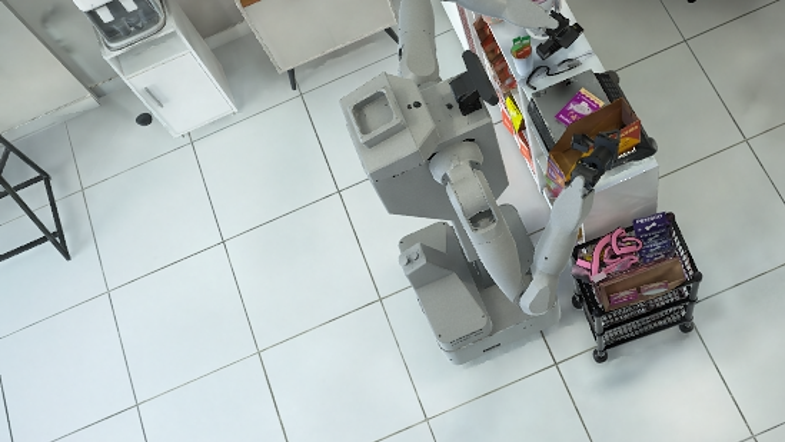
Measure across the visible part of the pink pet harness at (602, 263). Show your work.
True size ≈ 23.7 cm
Opposite edges: (583, 281), (634, 236)
Size in the image = sqrt((634 - 583)^2 + (281 - 236)^2) = 68 px
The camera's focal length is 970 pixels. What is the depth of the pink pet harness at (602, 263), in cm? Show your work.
Distance = focal length * true size / size in the image = 970 * 23.7 / 68 = 338.1 cm
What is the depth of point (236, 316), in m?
4.250
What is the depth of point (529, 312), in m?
2.961
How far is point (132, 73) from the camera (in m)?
4.118
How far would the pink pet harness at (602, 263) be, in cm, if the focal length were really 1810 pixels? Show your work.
Distance = focal length * true size / size in the image = 1810 * 23.7 / 68 = 630.8 cm
